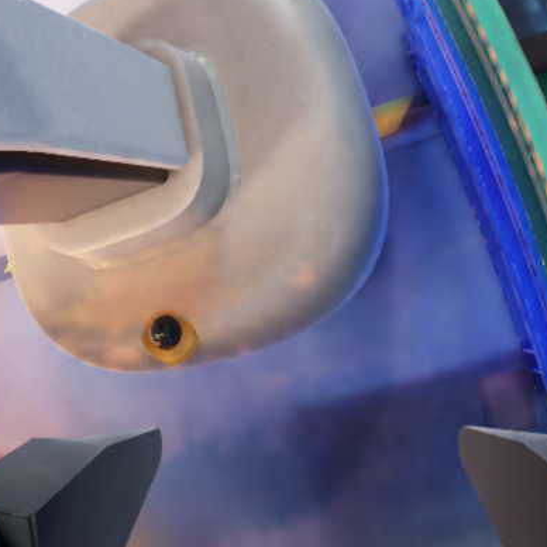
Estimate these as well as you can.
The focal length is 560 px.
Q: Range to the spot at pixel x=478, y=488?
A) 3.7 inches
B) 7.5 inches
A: A
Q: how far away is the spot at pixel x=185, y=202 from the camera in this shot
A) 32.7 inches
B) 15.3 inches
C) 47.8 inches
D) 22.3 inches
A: D
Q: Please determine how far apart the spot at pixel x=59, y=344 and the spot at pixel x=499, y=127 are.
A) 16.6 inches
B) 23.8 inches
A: B
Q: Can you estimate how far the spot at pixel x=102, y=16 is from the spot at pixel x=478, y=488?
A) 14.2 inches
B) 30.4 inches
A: B
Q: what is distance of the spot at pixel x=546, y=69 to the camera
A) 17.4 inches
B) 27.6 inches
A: A
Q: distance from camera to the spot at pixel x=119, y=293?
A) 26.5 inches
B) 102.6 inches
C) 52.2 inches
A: A
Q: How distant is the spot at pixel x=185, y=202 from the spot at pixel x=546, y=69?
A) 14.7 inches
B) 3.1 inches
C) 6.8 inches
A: A
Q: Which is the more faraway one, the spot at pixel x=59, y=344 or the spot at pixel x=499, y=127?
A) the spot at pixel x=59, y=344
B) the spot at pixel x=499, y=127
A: A
